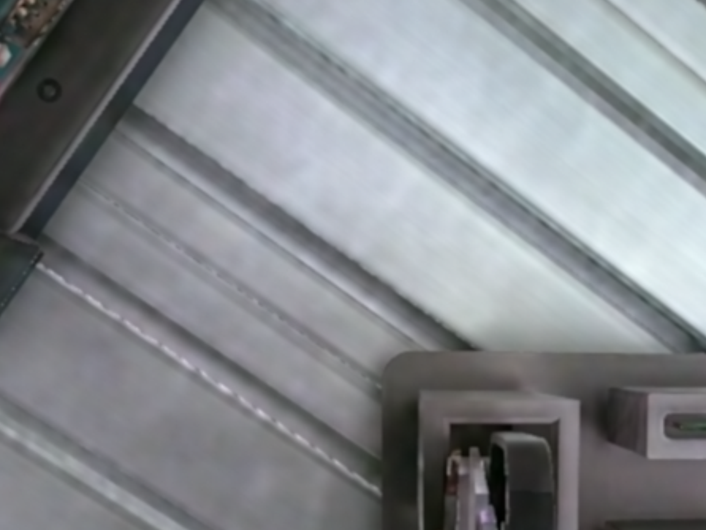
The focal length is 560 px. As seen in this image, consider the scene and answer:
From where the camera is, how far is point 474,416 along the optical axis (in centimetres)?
9.9

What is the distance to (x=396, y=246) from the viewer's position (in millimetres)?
154

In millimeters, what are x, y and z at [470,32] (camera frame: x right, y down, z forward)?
(34, -58, 161)

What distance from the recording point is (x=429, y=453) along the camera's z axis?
9.9cm

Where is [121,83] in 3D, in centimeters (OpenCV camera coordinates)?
(-5.1, -3.8, 15.8)

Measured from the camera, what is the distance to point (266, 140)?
0.532ft

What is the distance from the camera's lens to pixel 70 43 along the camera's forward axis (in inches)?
5.86

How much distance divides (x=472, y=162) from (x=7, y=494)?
149mm

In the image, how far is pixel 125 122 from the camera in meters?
0.180

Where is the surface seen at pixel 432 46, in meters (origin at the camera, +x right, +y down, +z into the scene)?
(0.024, -0.054, 0.162)

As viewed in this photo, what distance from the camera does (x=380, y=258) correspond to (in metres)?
0.154

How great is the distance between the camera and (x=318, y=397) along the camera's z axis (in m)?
0.149

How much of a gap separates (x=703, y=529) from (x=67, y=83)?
180 mm

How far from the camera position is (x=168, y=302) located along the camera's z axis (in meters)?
0.158
